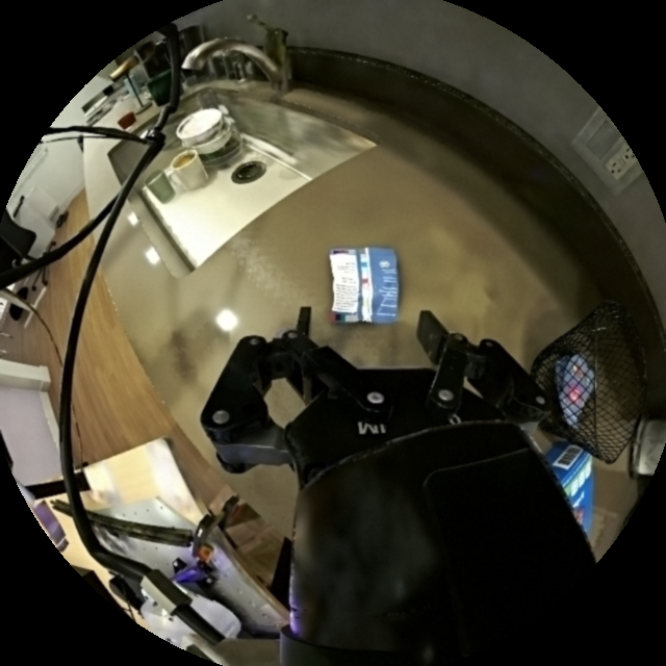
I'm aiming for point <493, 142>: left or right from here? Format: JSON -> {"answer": "right"}
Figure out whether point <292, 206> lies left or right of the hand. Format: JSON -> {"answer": "left"}
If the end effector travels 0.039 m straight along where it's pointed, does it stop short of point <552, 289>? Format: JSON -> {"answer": true}
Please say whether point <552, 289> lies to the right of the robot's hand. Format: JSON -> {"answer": true}
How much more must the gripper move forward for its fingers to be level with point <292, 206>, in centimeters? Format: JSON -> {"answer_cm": 15.1}
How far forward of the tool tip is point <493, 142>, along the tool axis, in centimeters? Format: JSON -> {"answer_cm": 22.4}
